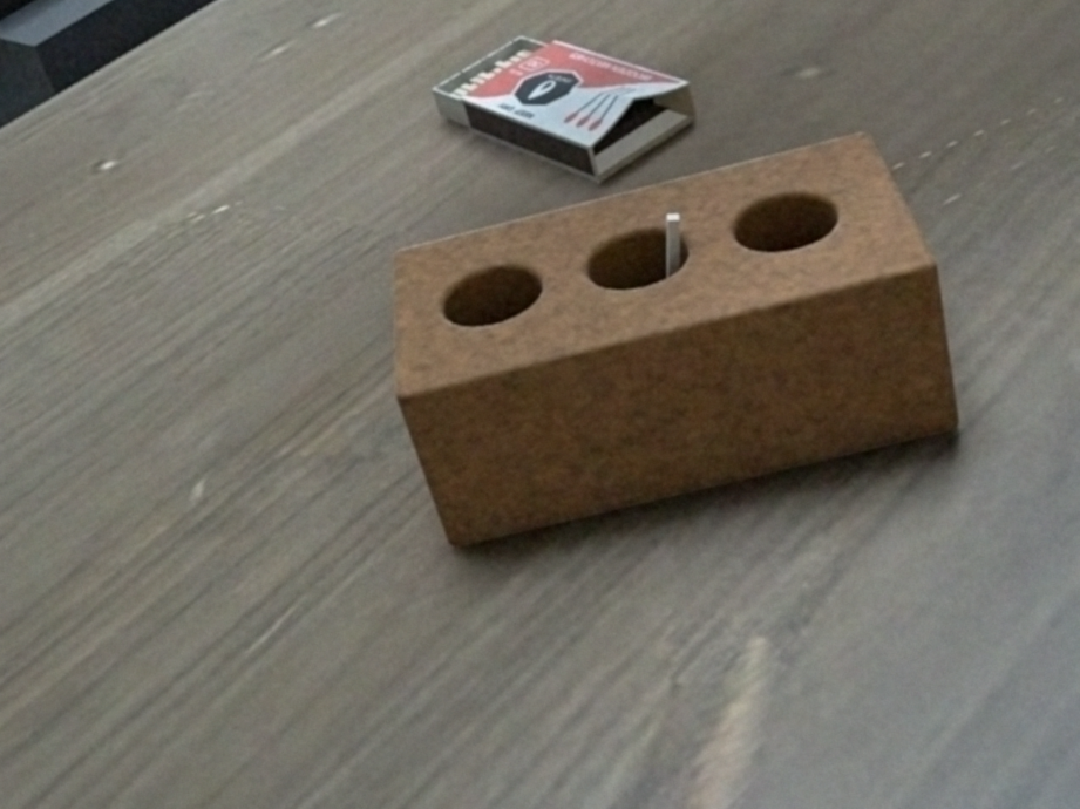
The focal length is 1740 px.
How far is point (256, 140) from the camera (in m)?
0.511
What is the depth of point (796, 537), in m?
0.316
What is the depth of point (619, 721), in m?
0.291
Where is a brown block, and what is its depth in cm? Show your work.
Pixel: (781, 257)
Opposite edges: (398, 407), (938, 273)
Apparent size = sqrt((938 - 398)^2 + (407 - 273)^2) = 556 px
Real size: about 9.9 cm
Distance from the camera = focal length * real size / apparent size = 1740 * 9.9 / 556 = 31.0 cm
